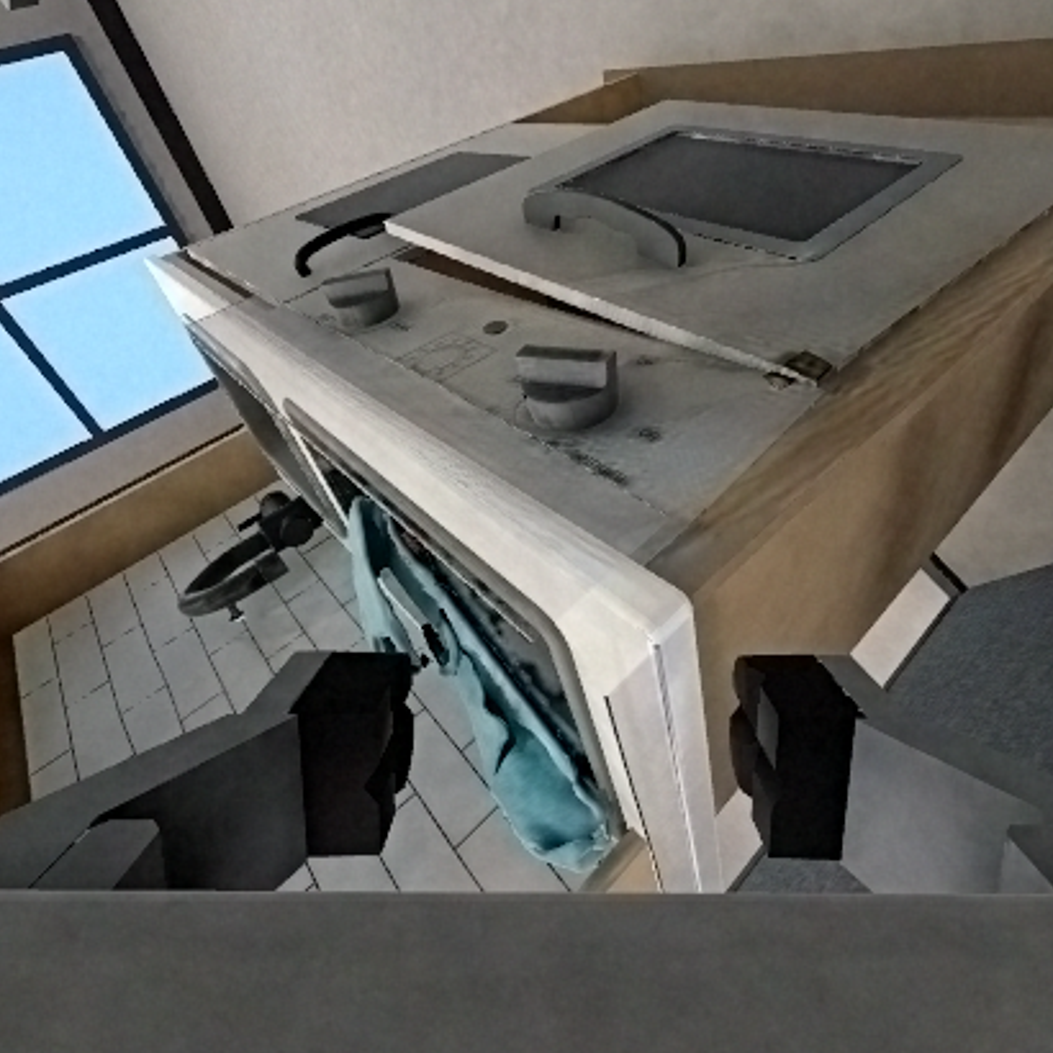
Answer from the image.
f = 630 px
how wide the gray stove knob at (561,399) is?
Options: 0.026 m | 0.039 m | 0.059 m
0.039 m
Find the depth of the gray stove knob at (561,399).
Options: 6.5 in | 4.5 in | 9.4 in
9.4 in
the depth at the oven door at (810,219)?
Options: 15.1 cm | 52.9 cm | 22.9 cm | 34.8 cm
34.8 cm
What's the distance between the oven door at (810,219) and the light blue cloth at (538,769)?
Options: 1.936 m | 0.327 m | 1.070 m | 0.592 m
0.327 m
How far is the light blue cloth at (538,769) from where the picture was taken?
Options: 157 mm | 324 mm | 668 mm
324 mm
